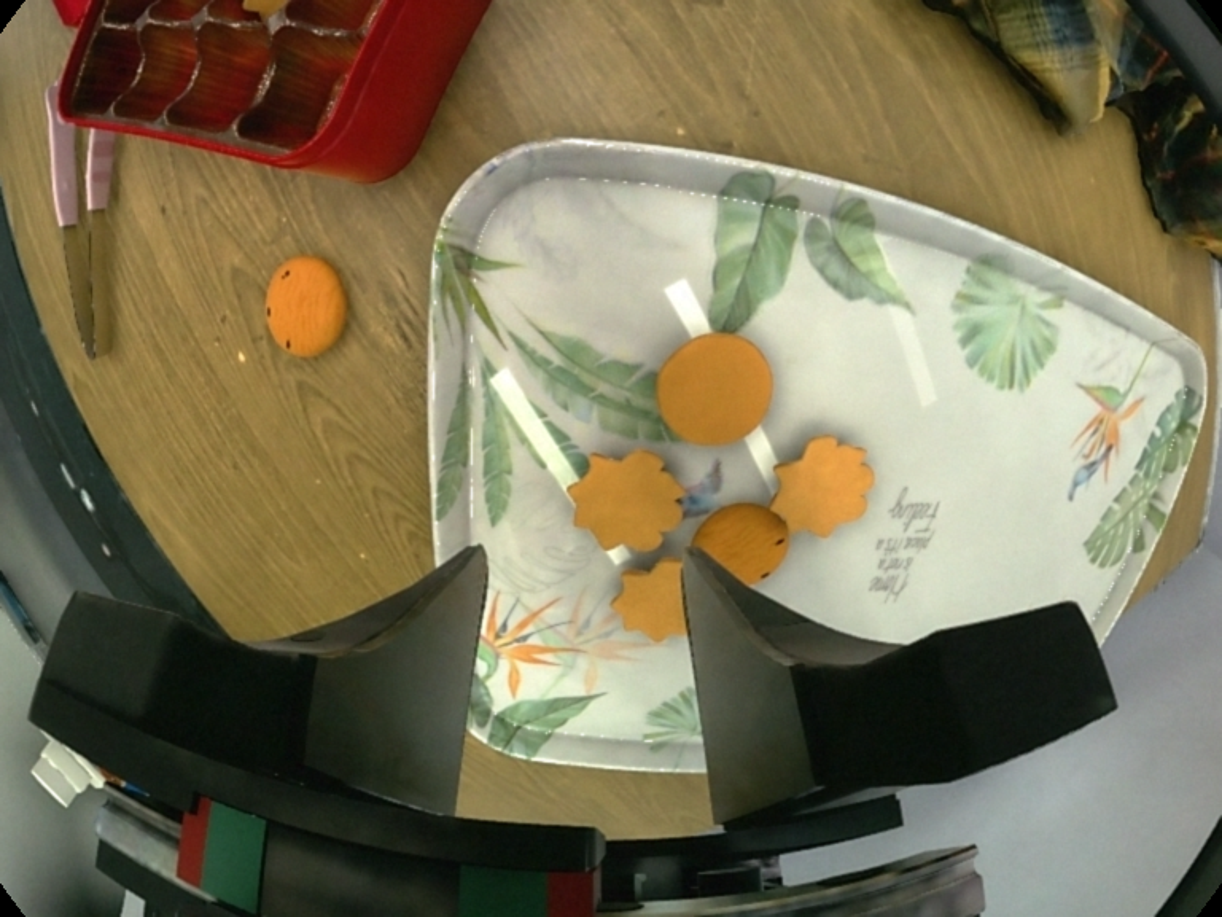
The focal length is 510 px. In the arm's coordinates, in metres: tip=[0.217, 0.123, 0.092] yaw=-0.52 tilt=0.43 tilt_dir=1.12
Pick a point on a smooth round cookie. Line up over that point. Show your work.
Smooth round cookie: pixel (721, 379)
Where the gripper would land: (593, 466)
Offset right in the picture ≈ 0.047 m
Offset up in the picture ≈ 0.031 m
Picture right, in the arm's axes = (cos(yaw), sin(yaw)) = (cos(-0.52), sin(-0.52)) = (0.868, -0.497)
Picture up, in the arm's axes = (-sin(yaw), cos(yaw)) = (0.497, 0.868)
Move = offset right * picture right + offset up * picture up = 0.047 * (0.868, -0.497) + 0.031 * (0.497, 0.868) = (0.056, 0.004) m
New position = tip + move = (0.217, 0.123) + (0.056, 0.004) = (0.273, 0.127) m
Length of the move = sqrt(0.056^2 + 0.004^2) = 0.056 m
Lined up to begin with (within 0.02 m)? 0.056 >= 0.02, so no
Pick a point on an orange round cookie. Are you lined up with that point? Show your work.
Orange round cookie: pixel (309, 300)
Where the gripper would land: (593, 466)
Offset right in the picture ≈ -0.115 m
Offset up in the picture ≈ 0.068 m
Picture right, in the arm's axes = (cos(yaw), sin(yaw)) = (cos(-0.52), sin(-0.52)) = (0.868, -0.497)
Picture up, in the arm's axes = (-sin(yaw), cos(yaw)) = (0.497, 0.868)
Move = offset right * picture right + offset up * picture up = -0.115 * (0.868, -0.497) + 0.068 * (0.497, 0.868) = (-0.066, 0.116) m
New position = tip + move = (0.217, 0.123) + (-0.066, 0.116) = (0.151, 0.239) m
Length of the move = sqrt((-0.066)^2 + 0.116^2) = 0.133 m
Lined up (within 0.02 m)? 0.133 >= 0.02, so no
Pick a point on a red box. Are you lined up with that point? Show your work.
Red box: pixel (435, 35)
Where the gripper would land: (593, 466)
Offset right in the picture ≈ -0.050 m
Offset up in the picture ≈ 0.158 m
Picture right, in the arm's axes = (cos(yaw), sin(yaw)) = (cos(-0.52), sin(-0.52)) = (0.868, -0.497)
Picture up, in the arm's axes = (-sin(yaw), cos(yaw)) = (0.497, 0.868)
Move = offset right * picture right + offset up * picture up = -0.050 * (0.868, -0.497) + 0.158 * (0.497, 0.868) = (0.035, 0.162) m
New position = tip + move = (0.217, 0.123) + (0.035, 0.162) = (0.252, 0.285) m
Length of the move = sqrt(0.035^2 + 0.162^2) = 0.166 m
Lined up (within 0.02 m)? 0.166 >= 0.02, so no
